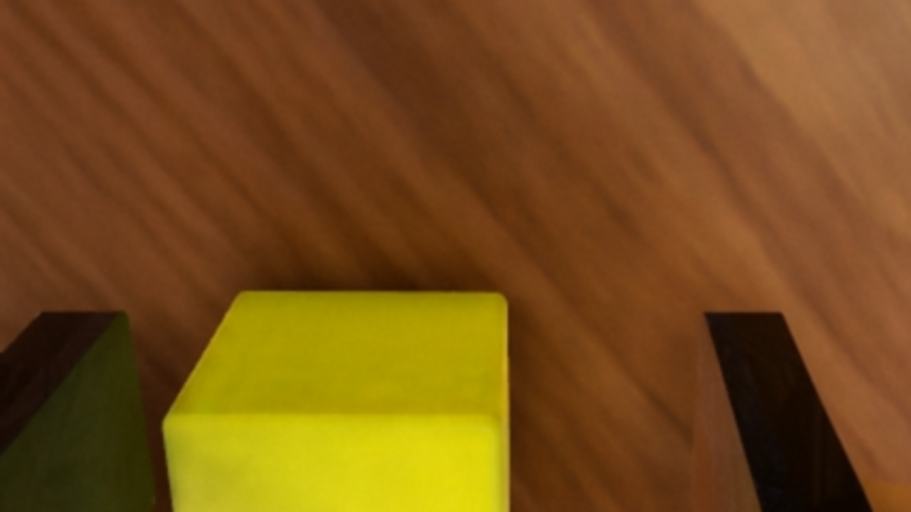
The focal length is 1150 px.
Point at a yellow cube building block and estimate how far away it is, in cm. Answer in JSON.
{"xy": [376, 419], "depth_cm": 9.6}
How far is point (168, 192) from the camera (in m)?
0.12
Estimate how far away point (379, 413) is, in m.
0.10
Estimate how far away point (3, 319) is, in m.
0.12
